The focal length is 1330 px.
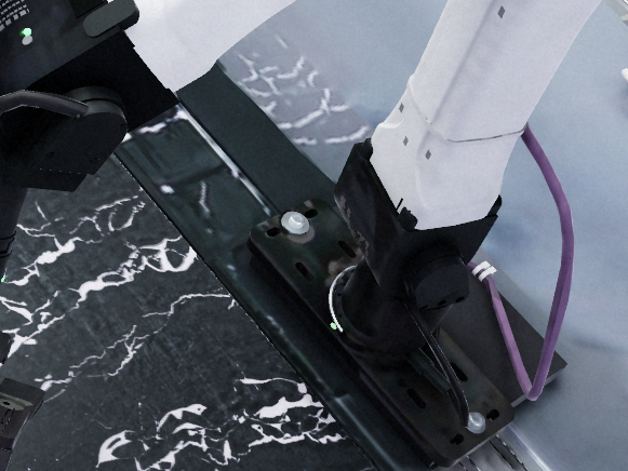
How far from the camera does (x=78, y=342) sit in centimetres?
80.1

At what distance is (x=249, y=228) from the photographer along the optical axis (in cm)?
90.8

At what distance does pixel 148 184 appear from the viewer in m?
0.90

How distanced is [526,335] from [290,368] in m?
0.17

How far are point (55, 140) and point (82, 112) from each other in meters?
0.02

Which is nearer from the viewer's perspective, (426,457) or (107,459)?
(107,459)

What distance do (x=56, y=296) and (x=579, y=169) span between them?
44.5cm

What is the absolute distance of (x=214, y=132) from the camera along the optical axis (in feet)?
3.12

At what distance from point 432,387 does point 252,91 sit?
282mm

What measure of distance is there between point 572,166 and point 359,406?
315 millimetres

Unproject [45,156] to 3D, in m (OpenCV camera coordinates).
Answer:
(-0.106, -0.031, 0.519)

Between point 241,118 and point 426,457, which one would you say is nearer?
point 426,457

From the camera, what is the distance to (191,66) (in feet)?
1.75

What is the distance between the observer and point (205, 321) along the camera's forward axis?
842 millimetres

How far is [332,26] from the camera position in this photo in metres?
1.07

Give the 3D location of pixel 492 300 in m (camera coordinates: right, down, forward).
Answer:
(0.120, 0.044, 0.905)

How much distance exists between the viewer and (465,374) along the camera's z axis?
0.85 m

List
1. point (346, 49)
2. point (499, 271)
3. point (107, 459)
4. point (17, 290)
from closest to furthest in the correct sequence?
point (107, 459), point (17, 290), point (499, 271), point (346, 49)

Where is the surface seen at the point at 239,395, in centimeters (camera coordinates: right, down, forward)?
(-4.6, 9.9, 81.5)

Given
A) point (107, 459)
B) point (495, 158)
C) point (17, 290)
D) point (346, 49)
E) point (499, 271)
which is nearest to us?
point (495, 158)

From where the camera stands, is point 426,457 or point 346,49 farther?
point 346,49

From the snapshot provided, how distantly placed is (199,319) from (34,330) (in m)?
0.11

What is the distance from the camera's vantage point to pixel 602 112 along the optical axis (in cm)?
110.6
